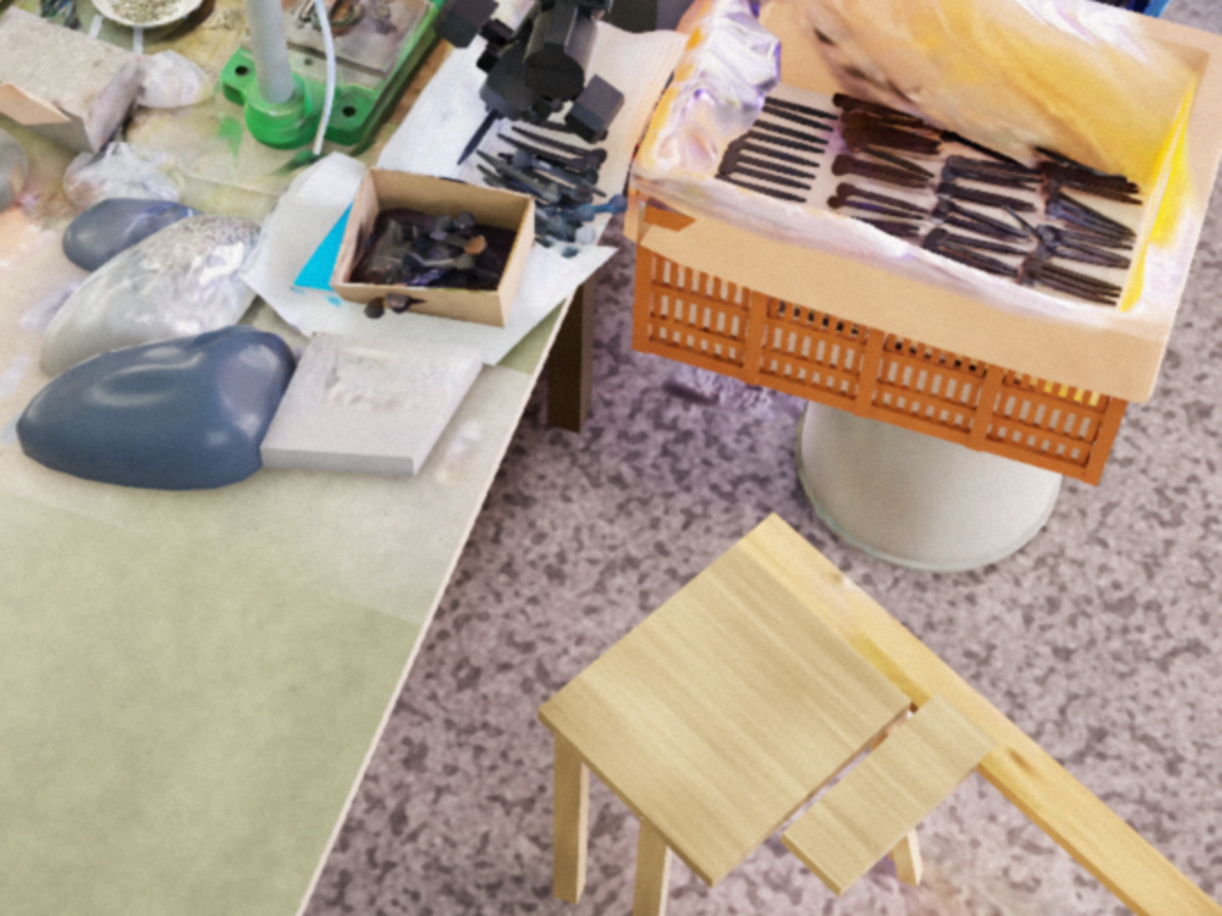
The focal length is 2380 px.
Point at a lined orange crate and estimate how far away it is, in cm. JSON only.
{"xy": [1029, 81], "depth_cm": 239.3}
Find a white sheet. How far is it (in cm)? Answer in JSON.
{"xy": [334, 174], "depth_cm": 225.1}
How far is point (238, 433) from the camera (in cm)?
204.5
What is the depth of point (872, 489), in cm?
256.6
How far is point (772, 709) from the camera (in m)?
2.117
